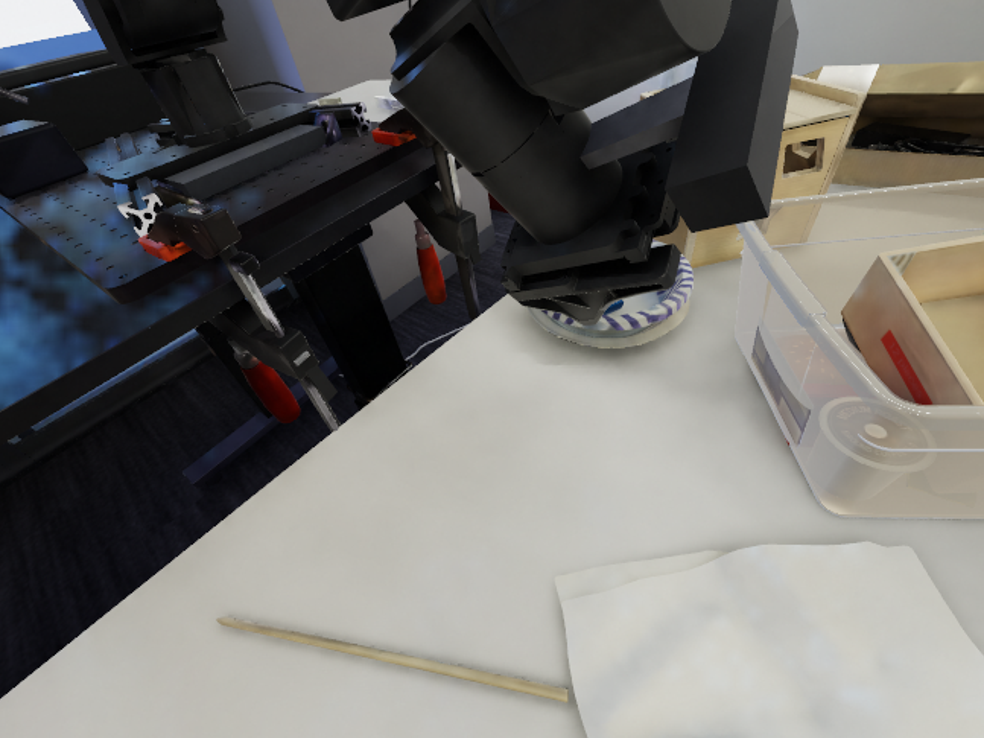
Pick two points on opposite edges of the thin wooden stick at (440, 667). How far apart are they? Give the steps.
Real span: about 20.9 cm
Endpoints: (217, 618), (568, 696)
Apparent span = sqrt((568 - 217)^2 + (696 - 618)^2) = 360 px
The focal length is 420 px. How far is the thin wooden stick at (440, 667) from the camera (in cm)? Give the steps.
Distance = focal length * real span / apparent span = 420 * 20.9 / 360 = 24.4 cm
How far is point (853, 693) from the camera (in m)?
0.18
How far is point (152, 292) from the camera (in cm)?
27.7
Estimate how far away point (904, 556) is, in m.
0.21
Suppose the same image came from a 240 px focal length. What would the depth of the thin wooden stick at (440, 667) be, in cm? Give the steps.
Distance = focal length * real span / apparent span = 240 * 20.9 / 360 = 13.9 cm
